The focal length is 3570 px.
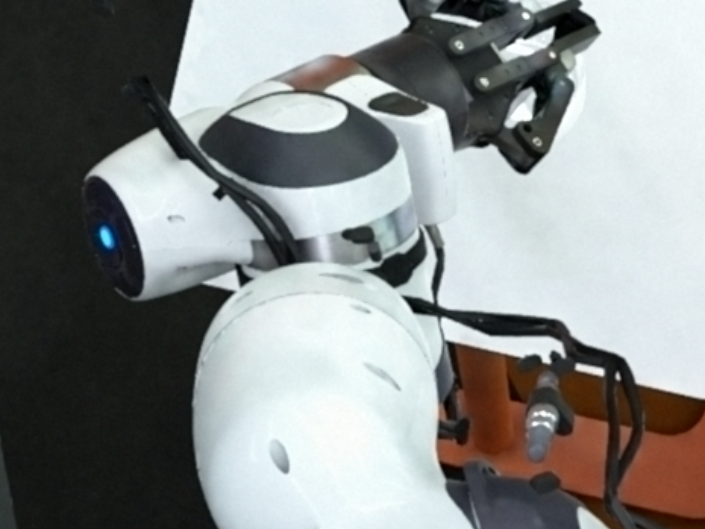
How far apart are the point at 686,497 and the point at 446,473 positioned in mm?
190

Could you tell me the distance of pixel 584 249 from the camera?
2205 mm

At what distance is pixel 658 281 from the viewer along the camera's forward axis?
2.198 meters

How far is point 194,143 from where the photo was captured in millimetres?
1878

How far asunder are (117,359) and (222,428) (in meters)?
1.337

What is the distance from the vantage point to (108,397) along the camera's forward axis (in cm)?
285.8

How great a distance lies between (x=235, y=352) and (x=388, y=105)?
0.380 metres

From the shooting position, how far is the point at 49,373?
286.5 cm

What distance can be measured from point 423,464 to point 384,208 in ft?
1.021

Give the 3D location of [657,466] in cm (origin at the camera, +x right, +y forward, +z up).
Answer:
(23.9, 279.9, -15.9)

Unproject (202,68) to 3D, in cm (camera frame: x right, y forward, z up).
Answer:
(-9.4, 224.3, 12.3)

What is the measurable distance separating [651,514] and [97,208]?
1.023 meters

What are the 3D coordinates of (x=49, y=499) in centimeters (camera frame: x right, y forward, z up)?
(-24.0, 285.0, -18.6)

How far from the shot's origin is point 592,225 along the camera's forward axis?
2.207m

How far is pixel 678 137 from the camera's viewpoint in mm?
2210

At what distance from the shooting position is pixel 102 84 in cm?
289.7

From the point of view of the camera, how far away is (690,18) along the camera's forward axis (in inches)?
87.43
